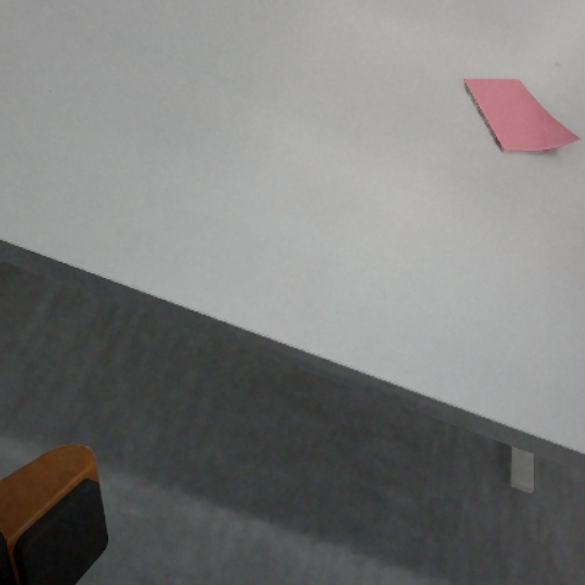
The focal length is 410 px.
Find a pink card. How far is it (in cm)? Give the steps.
Location: (499, 104)
Edge pixels: (473, 79), (547, 149)
Apparent span = sqrt((547 - 473)**2 + (149 - 79)**2) = 102 px
Physical span ~ 6.9 cm
Distance = focal length * physical span / apparent span = 410 * 6.9 / 102 = 27.7 cm
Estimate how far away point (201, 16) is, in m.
0.252
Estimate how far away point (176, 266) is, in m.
0.180
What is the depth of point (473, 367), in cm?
19.0
